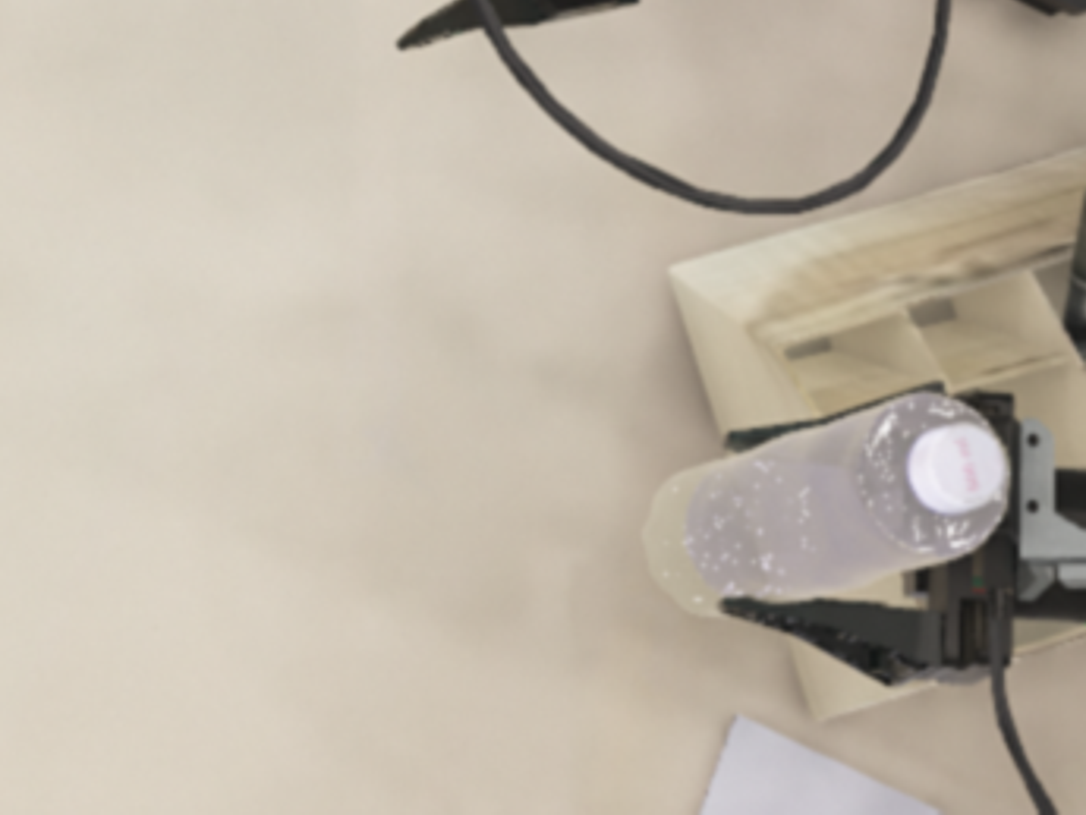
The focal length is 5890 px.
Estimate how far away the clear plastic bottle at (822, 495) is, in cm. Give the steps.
Actual size ~ 5.9 cm
Endpoints: (802, 431), (853, 588)
Size in the image = sqrt((853 - 802)**2 + (588 - 431)**2) = 165 px
Depth = focal length * actual size / size in the image = 5890 * 5.9 / 165 = 210.6 cm
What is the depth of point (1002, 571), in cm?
210.3
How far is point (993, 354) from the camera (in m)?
2.361
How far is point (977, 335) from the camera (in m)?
2.389
